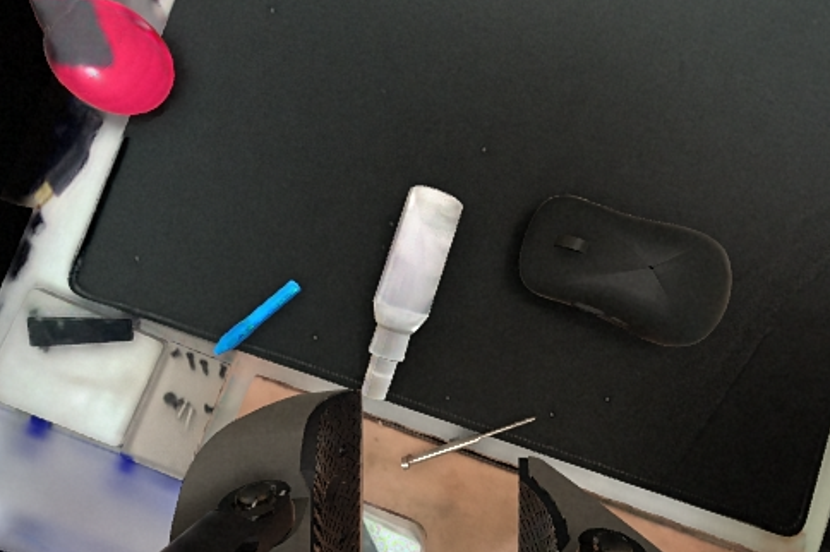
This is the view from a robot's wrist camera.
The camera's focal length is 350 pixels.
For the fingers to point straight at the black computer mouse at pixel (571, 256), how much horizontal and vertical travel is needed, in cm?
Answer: 6.5 right, then 7.1 up
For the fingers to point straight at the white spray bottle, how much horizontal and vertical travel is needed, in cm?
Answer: 2.5 left, then 4.4 up
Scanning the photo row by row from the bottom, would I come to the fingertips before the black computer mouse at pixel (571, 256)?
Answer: yes
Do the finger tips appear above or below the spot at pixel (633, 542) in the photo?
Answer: above
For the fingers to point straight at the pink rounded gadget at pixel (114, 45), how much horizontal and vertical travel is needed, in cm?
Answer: 16.3 left, then 17.5 up
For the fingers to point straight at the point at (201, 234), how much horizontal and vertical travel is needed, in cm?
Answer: 14.2 left, then 8.7 up
